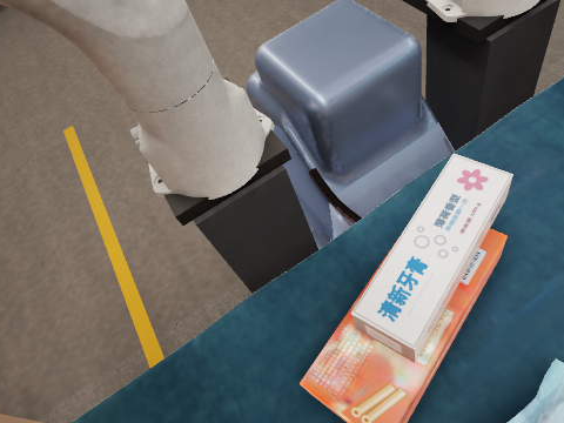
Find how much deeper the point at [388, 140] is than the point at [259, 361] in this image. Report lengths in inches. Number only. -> 10.9
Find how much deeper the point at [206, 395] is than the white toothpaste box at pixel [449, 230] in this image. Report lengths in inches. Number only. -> 2.5
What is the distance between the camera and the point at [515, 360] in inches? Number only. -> 14.8
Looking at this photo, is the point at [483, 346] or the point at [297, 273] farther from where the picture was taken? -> point at [297, 273]
